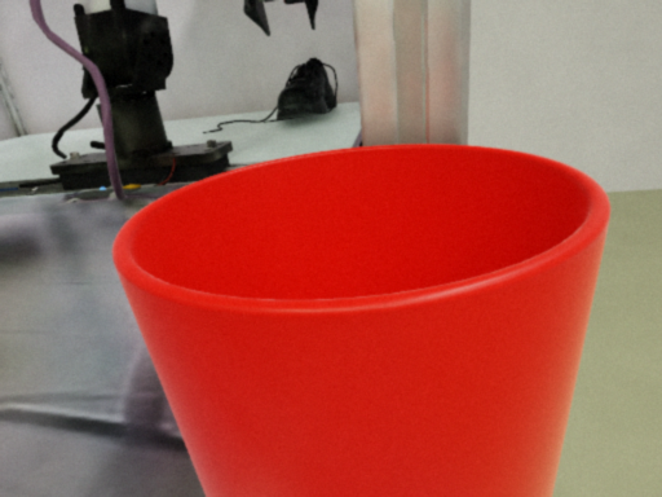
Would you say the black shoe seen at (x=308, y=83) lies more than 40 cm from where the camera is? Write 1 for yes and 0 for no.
1
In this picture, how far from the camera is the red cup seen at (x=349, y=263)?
12.5 cm
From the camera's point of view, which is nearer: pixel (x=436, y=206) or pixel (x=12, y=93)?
Pixel (x=436, y=206)
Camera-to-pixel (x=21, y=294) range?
21.8 cm
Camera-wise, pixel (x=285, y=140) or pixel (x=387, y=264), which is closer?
Pixel (x=387, y=264)
